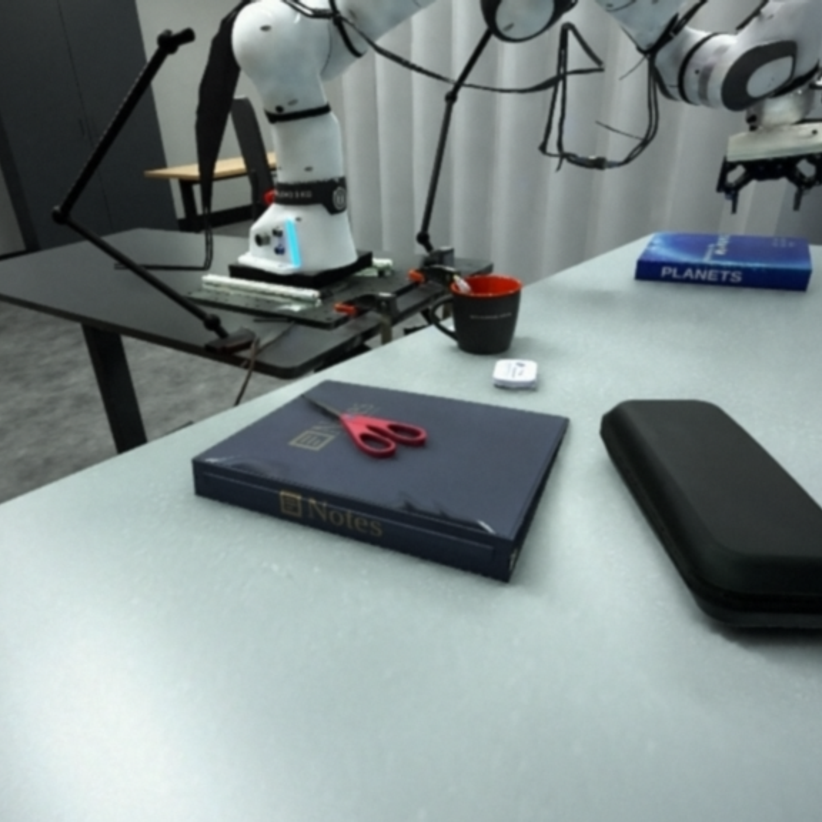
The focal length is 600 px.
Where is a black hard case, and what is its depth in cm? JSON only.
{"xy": [732, 491], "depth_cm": 41.6}
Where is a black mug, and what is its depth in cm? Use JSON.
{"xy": [487, 310], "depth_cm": 76.1}
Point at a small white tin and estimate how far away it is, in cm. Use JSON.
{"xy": [517, 374], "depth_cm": 70.7}
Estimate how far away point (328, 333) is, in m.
0.898
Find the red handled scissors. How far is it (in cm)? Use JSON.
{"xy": [357, 431], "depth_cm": 58.3}
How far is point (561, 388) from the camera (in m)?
0.697
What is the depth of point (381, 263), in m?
1.111
